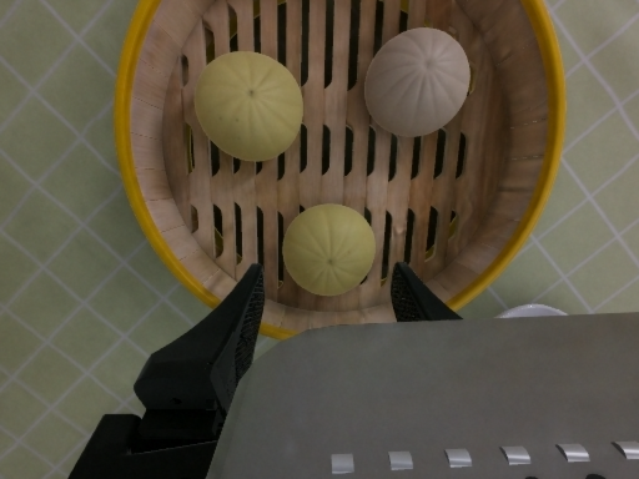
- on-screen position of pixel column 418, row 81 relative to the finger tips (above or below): Above.
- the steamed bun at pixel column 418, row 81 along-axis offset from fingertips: 3.9cm.
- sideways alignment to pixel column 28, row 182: 21.0cm left.
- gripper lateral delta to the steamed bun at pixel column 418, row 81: 4.1cm right.
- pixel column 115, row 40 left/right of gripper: Left.
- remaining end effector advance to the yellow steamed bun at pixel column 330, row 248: 0.7cm.
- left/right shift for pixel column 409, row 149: 5.0cm right.
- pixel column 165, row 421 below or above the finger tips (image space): Below.
